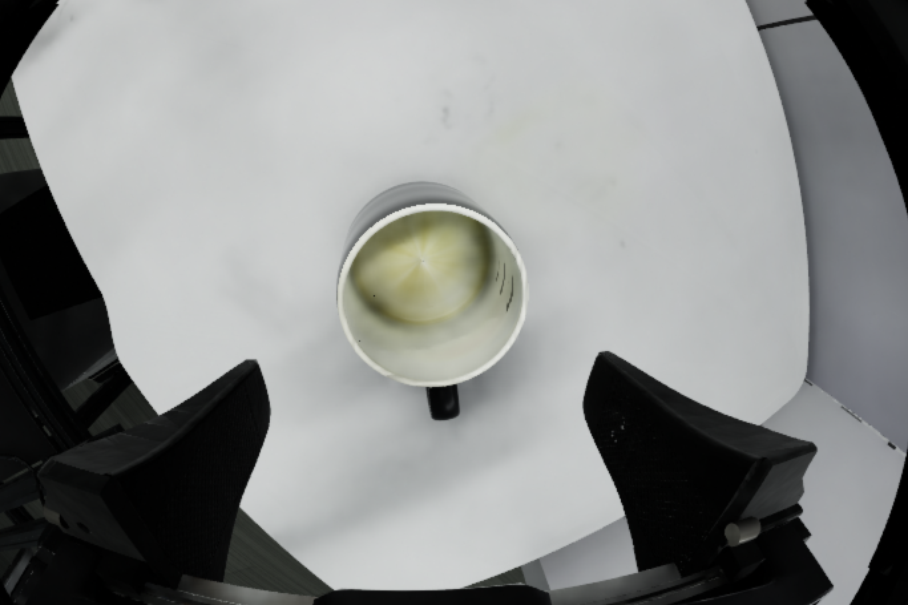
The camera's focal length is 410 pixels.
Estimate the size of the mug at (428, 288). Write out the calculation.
Real span: about 9.3 cm
Edges: (351, 224), (505, 352)
Apparent span = sqrt((505 - 351)^2 + (352 - 224)^2) = 200 px
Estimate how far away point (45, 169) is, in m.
0.21
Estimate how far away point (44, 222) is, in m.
0.46
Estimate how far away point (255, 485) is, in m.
0.31
